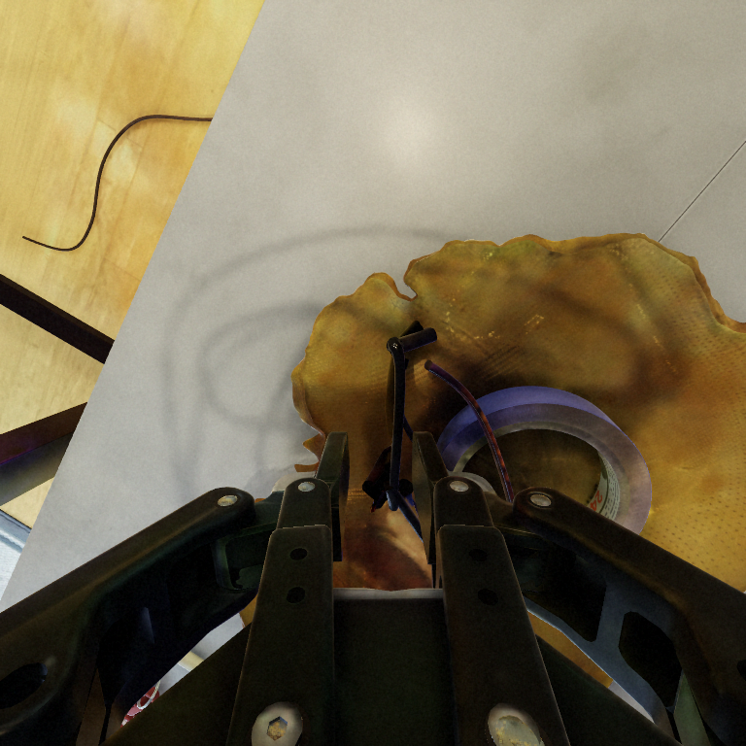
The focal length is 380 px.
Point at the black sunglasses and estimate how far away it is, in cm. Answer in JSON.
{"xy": [382, 491], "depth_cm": 15.8}
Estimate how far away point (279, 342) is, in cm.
22.6
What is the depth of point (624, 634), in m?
0.074
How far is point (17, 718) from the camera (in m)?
0.047
